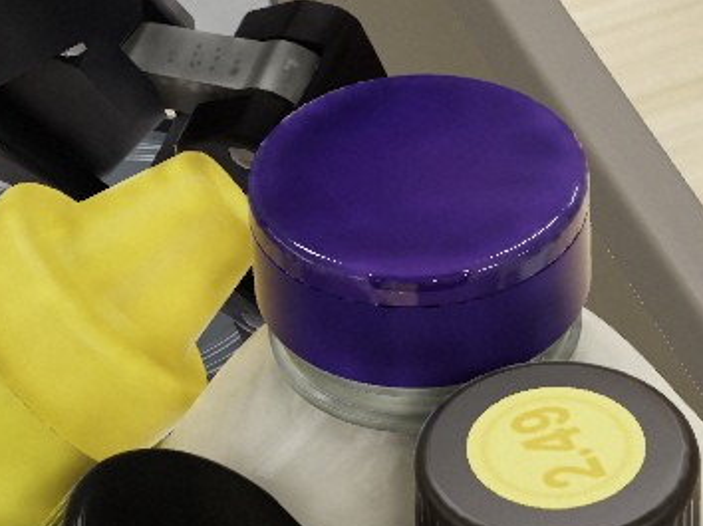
Q: What's the distance from my viewpoint to point column 404, row 298?
a. 165 millimetres
b. 348 millimetres
A: b.
Q: Can you measure point column 231, row 517 to point column 306, row 376, in mm?
A: 19 millimetres
Q: how far away is point column 231, row 517 from the camera in this shot
a. 240 millimetres
b. 365 millimetres
A: b.
Q: Any idea how far point column 404, row 298 is from point column 54, row 20?
a. 22 millimetres
b. 69 millimetres
c. 123 millimetres
d. 39 millimetres
A: c.
Q: Estimate the distance from the camera to point column 54, row 20.
a. 276 millimetres
b. 454 millimetres
A: b.
Q: How far does the camera sit from point column 207, row 128?
a. 217 millimetres
b. 463 millimetres
A: b.
Q: How far apart are point column 207, row 128 and point column 290, row 280 in real space, point to point?
a. 112 millimetres
b. 225 millimetres
c. 450 millimetres
d. 56 millimetres
A: a.
Q: whats closer to the camera point column 290, row 280 or point column 163, row 165
a. point column 163, row 165
b. point column 290, row 280
A: b.
